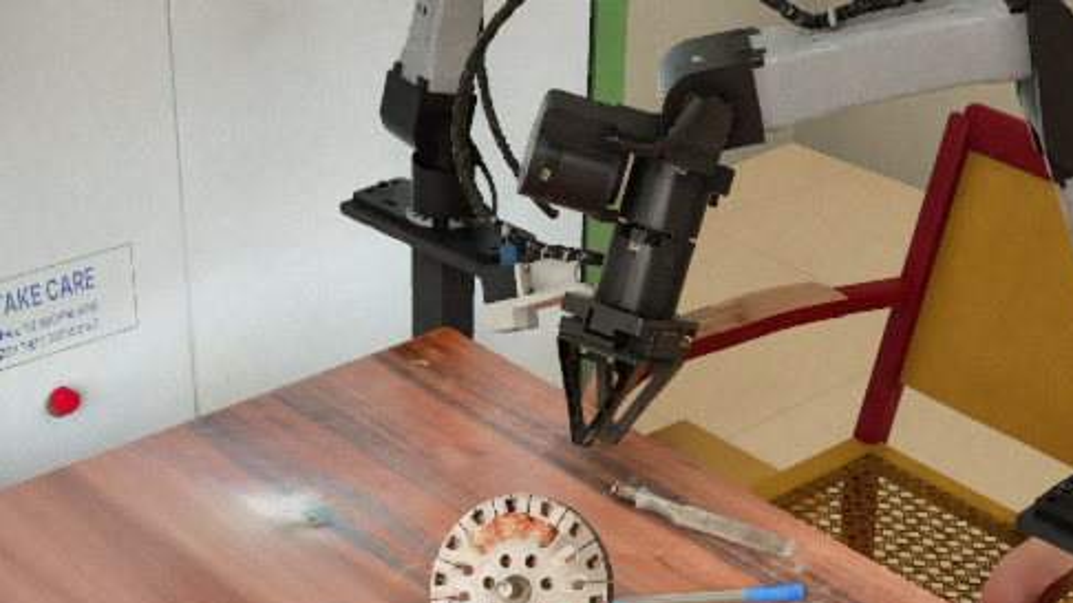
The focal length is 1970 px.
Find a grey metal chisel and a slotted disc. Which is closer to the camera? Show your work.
Grey metal chisel: at (720, 526), depth ≈ 150.0 cm
Slotted disc: at (515, 595), depth ≈ 128.2 cm
Comparison: 128.2 < 150.0
Closer to the camera: slotted disc
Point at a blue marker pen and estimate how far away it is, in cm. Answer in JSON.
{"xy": [672, 601], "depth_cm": 140.1}
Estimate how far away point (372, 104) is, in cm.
209.2
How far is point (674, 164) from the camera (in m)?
1.285
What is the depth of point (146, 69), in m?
1.863
